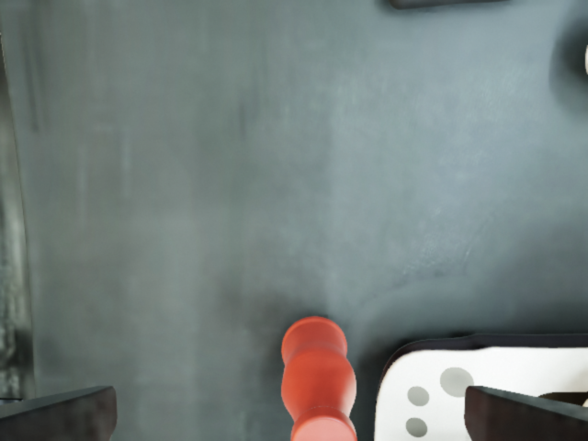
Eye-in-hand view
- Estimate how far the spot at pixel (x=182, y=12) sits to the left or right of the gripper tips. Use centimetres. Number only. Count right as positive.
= -4.6
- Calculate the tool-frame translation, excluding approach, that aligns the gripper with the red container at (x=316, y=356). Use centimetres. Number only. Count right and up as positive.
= (0.9, -1.4)
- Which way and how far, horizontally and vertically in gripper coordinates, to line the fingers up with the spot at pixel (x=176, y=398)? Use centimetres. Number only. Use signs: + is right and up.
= (-5.5, -5.4)
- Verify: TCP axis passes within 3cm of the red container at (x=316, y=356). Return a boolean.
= True
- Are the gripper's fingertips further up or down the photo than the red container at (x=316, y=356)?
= Down
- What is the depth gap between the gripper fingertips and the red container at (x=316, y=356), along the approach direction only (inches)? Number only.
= 2.2
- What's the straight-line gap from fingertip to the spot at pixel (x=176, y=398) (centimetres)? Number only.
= 12.5
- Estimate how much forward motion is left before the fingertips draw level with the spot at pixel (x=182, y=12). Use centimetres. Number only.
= 9.5
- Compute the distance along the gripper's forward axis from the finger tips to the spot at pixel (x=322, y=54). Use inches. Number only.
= 3.7
